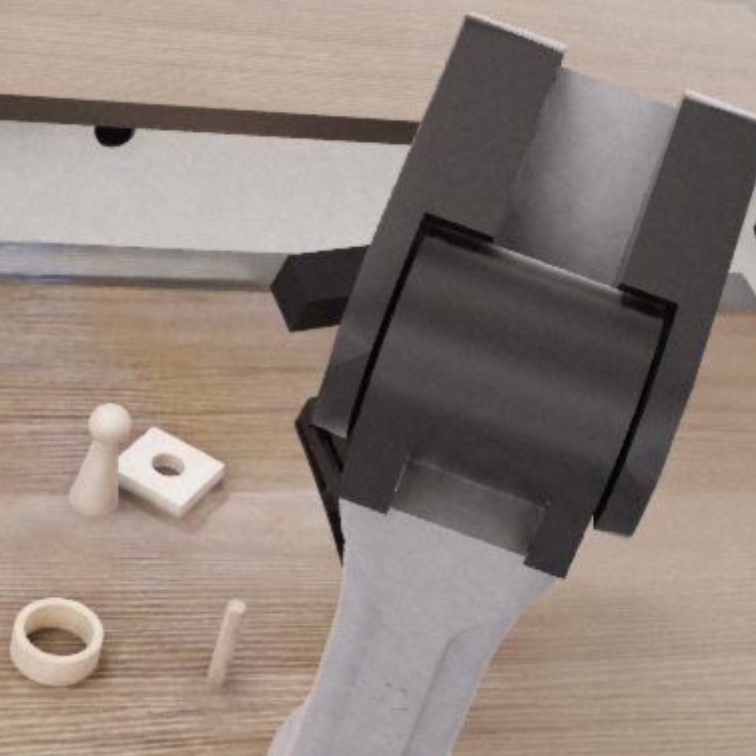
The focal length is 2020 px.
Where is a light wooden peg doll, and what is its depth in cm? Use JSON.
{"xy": [101, 464], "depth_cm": 98.9}
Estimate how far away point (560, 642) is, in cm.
102.4
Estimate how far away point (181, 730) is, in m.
0.912
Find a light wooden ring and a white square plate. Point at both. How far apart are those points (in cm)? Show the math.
Light wooden ring: pixel (63, 670), depth: about 90.6 cm
White square plate: pixel (203, 472), depth: about 103.7 cm
Gap across the image: about 9.6 cm
Depth gap = 103.7 - 90.6 = 13.1 cm
Total distance = sqrt(gap across the image^2 + depth gap^2) = sqrt(9.6^2 + 13.1^2) = 16.2 cm
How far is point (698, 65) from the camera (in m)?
1.269
